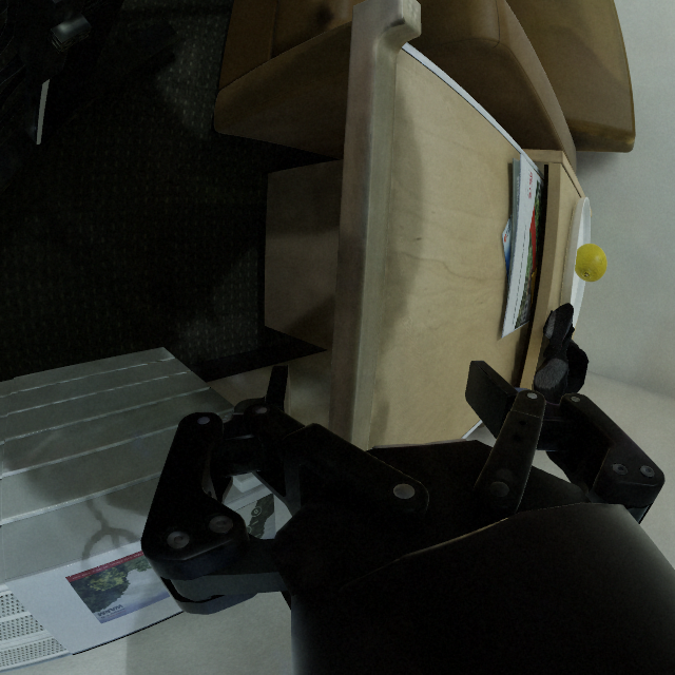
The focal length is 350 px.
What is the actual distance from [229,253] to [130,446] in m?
0.620

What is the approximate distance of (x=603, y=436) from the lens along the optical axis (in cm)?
8.9

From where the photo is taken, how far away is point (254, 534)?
0.292 m

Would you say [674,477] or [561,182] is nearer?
[561,182]

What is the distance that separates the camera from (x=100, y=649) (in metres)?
0.177

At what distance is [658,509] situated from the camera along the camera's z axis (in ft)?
1.133

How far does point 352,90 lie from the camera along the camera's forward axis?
6.18 inches

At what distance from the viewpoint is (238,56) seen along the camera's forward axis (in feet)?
1.838

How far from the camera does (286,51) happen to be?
0.469 meters

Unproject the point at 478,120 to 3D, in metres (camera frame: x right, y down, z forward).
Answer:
(0.120, -0.184, 0.242)

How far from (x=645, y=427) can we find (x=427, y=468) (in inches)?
35.33

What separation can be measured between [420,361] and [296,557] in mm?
204

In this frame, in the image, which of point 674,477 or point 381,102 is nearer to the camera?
point 381,102

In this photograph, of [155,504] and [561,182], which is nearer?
[155,504]

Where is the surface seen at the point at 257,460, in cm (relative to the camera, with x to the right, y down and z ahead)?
(-2.7, 4.1, 11.0)

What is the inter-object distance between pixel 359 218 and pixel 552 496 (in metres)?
0.149

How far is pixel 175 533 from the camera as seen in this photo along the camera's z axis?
0.061m
